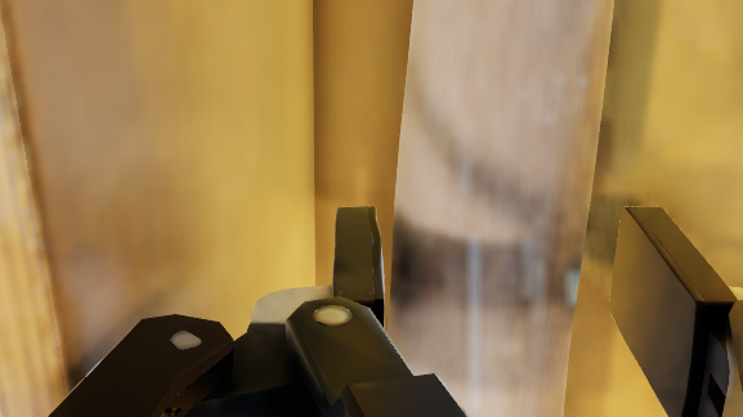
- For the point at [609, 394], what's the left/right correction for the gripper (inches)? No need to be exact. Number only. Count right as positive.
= +1
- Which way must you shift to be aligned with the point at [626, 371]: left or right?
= right
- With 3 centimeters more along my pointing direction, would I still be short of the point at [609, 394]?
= nope
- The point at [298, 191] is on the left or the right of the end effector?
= left
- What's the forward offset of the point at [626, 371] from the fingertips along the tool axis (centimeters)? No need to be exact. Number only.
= 1
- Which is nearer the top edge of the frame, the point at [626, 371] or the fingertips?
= the fingertips
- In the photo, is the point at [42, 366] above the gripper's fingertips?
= nope
